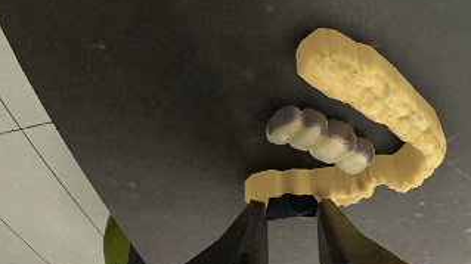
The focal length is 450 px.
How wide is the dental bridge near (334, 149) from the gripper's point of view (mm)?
12

